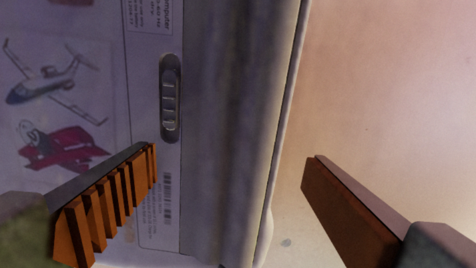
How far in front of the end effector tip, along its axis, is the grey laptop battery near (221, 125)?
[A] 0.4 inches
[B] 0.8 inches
B
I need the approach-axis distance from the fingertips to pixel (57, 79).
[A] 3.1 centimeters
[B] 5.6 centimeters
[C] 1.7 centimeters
A
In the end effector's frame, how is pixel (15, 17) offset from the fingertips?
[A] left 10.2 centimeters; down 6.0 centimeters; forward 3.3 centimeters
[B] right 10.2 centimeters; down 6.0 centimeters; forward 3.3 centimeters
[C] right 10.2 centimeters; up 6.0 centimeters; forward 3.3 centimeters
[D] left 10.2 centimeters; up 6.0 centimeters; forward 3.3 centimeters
D
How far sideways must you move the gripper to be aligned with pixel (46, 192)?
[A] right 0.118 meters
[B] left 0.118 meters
B
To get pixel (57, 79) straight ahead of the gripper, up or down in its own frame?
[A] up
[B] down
A
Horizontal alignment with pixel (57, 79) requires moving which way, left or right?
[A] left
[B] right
A
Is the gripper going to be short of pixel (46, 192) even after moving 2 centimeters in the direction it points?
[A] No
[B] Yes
B
